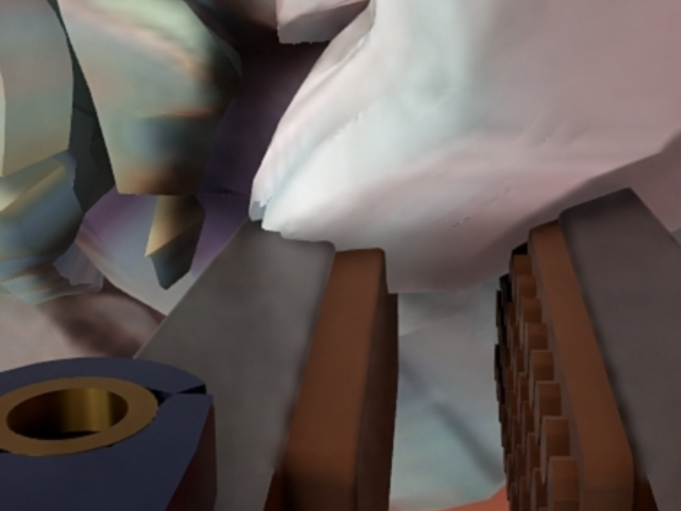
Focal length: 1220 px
quick q: the point at (x=405, y=364) under 13 inches from the cam?
yes
Say how far the point at (x=405, y=364) is from the point at (x=78, y=129).
Approximately 2.1 inches.
Determine whether the point at (x=631, y=417) is positioned farther from the camera than the point at (x=443, y=54).
no
Now find how far the point at (x=677, y=203) is from the point at (x=443, y=54).
Straight line: 1.1 inches.
Guess how far the point at (x=677, y=203) is from the lens.
Somewhere near 3.8 inches.
Need depth of the point at (x=175, y=107) from the camera.
I'd say 4.0 inches.
The point at (x=78, y=129) — depth?
Around 5.2 inches.
So how far is the point at (x=175, y=107) from the point at (x=631, y=417)?
~2.4 inches
